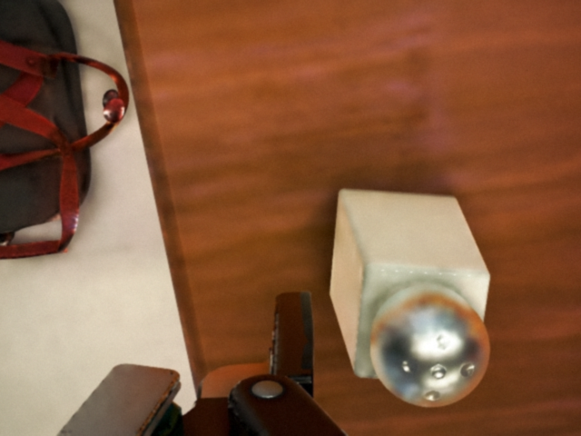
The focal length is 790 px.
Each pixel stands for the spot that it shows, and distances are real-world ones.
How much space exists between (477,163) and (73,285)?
0.906 m

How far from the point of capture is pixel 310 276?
24.0 cm

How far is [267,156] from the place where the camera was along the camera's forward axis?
9.04 inches

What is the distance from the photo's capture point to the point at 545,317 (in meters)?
0.244

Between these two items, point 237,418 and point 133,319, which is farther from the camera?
point 133,319

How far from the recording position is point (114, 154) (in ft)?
3.304

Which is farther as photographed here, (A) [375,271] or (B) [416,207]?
(B) [416,207]

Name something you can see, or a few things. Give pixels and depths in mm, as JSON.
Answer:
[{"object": "white block", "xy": [435, 335], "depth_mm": 161}]

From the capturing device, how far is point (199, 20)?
0.717 ft

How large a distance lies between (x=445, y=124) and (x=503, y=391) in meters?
0.089

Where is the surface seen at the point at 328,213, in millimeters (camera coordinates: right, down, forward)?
(11, -1, 235)

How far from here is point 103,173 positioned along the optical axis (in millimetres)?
1014

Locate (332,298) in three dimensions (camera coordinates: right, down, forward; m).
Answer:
(0.012, 0.024, 0.232)

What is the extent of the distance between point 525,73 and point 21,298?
959mm

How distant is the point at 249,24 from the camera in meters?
0.219

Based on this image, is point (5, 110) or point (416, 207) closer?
point (416, 207)

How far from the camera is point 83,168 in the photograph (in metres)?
0.950

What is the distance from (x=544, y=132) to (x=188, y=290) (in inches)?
4.55
